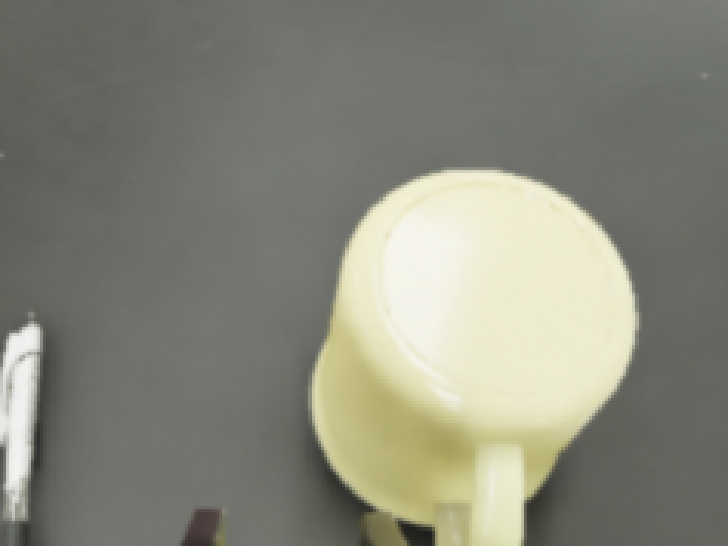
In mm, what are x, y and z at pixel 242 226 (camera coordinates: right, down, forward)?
(-50, -19, 312)

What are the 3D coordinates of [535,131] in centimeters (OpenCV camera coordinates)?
(8.3, -6.8, 35.8)

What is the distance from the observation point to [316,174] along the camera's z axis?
33.0 cm

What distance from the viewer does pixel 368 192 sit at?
328mm

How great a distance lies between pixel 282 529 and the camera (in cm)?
24.8

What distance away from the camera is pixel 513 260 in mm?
210

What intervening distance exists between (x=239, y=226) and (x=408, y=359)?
0.470 ft

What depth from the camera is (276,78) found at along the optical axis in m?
0.360

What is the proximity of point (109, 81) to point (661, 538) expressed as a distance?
31.8cm

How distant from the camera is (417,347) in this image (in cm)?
19.3

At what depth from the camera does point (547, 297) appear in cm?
20.4

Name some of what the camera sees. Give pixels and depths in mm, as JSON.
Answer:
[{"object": "yellow cup", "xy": [451, 313], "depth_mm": 199}]

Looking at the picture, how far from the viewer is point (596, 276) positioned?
210 mm

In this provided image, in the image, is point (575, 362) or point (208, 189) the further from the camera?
point (208, 189)

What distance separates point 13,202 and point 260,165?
11.1 cm

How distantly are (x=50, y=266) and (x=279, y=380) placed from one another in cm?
10.7

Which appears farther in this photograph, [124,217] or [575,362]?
[124,217]
